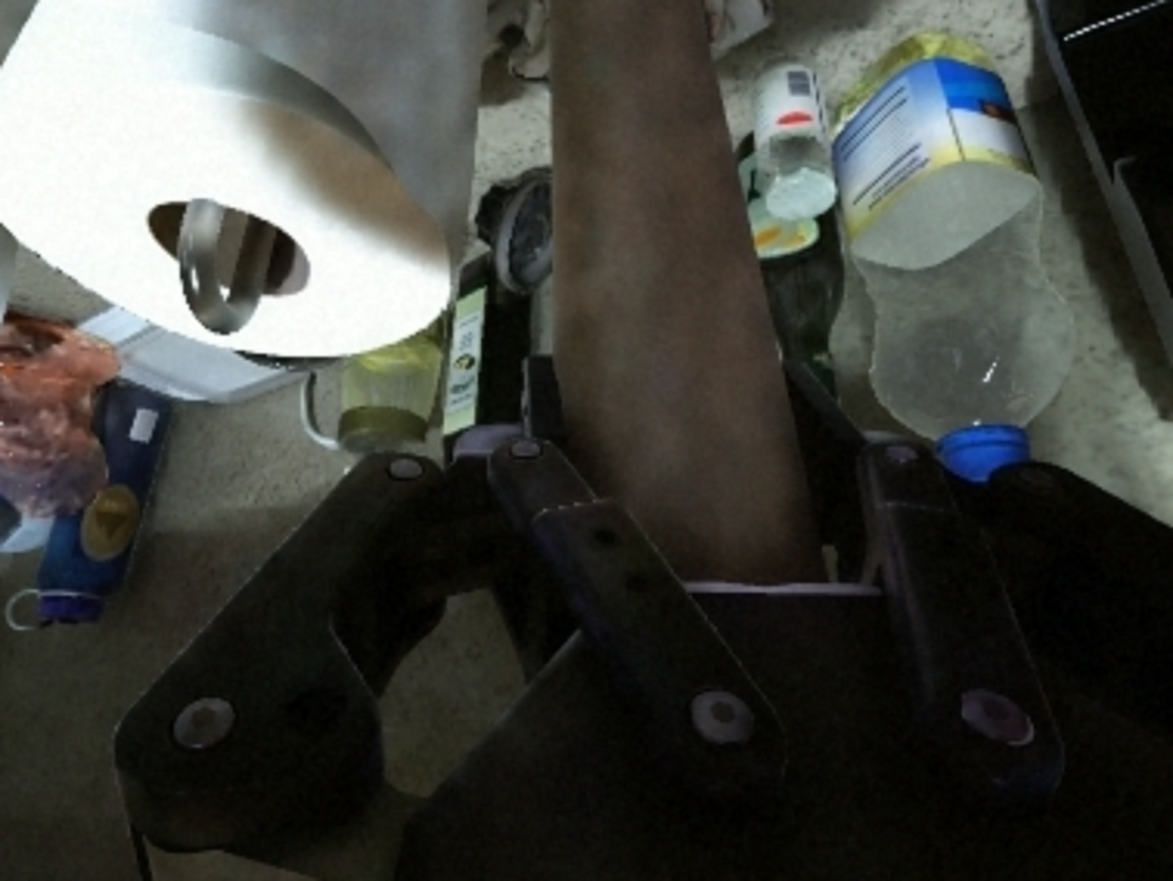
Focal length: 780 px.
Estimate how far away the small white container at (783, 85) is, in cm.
46.4
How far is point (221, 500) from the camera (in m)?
0.917
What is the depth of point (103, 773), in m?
0.835
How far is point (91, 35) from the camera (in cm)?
17.2
